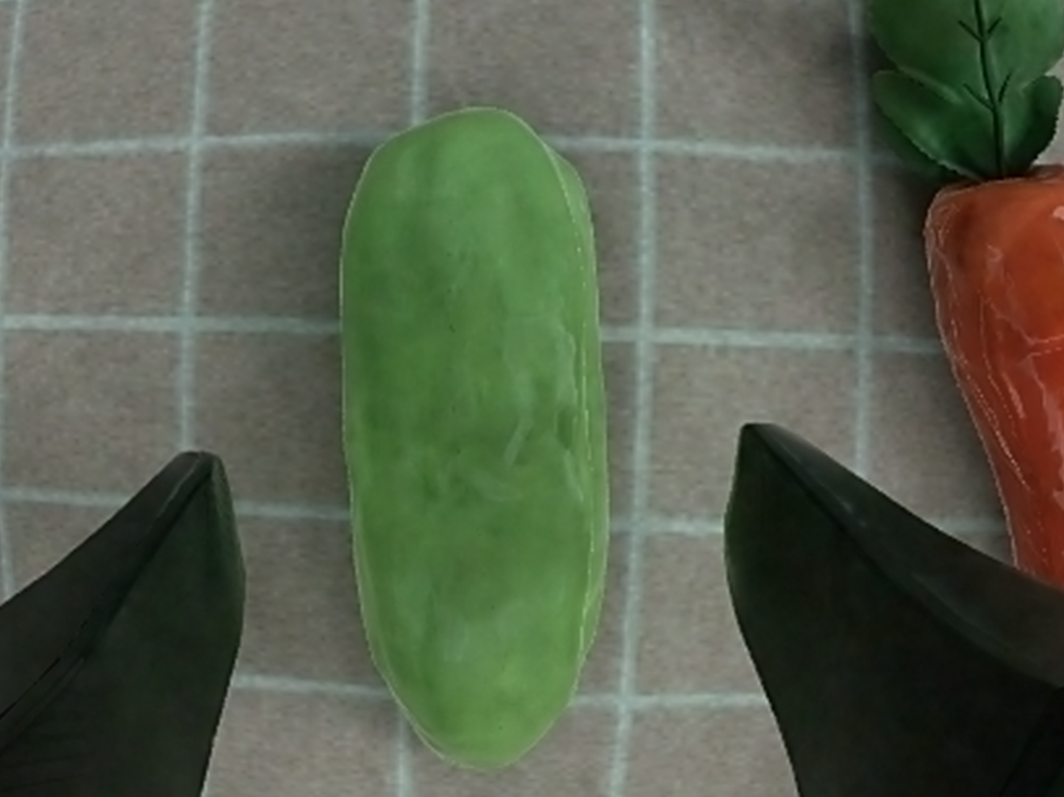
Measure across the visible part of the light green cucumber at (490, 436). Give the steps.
True span ≈ 4.5 cm
Endpoints: (343, 442), (606, 433)
Span in the image = √((606 - 343)² + (442 - 433)²) = 263 px
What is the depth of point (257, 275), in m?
0.189
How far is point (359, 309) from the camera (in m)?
0.148
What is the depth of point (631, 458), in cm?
18.5
